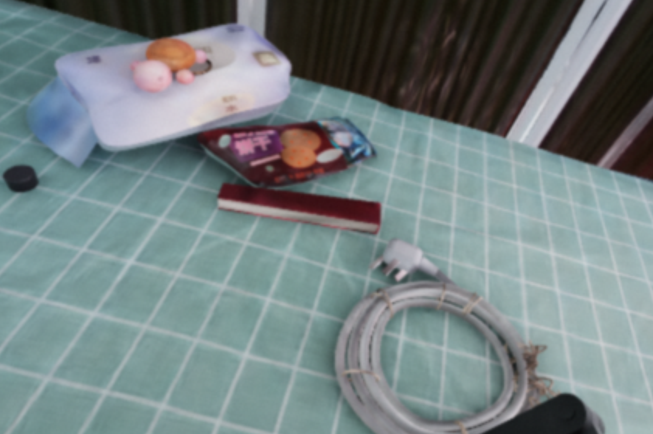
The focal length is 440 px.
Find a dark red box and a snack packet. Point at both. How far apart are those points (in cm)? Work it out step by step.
Dark red box: at (359, 210), depth ≈ 44.1 cm
Snack packet: at (267, 152), depth ≈ 45.0 cm
Offset in the image plane ≈ 11.1 cm
Depth offset = 45.0 - 44.1 = 0.9 cm
Straight-line distance = √(offset in the image plane² + depth offset²) = √(11.1² + 0.9²) = 11.1 cm
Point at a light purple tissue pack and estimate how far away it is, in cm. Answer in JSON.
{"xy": [81, 120], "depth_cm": 40.6}
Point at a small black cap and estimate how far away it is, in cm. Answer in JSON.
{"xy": [14, 182], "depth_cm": 37.3}
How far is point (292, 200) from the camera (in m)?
0.428
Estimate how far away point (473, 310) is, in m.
0.394
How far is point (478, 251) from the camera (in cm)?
46.5
